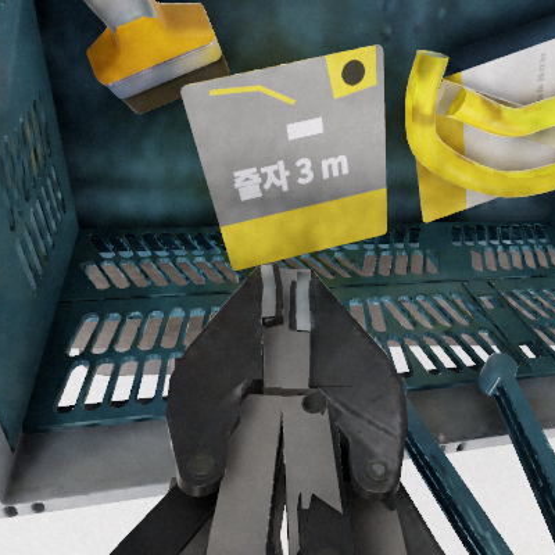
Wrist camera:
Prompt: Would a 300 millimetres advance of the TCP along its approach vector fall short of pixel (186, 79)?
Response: no

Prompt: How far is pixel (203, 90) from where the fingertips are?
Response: Looks like 95 millimetres.

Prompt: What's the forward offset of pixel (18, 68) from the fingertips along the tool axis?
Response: Still 76 millimetres.

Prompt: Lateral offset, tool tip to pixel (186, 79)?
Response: About 43 millimetres left, I think.

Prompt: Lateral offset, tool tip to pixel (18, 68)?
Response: Just about 90 millimetres left.

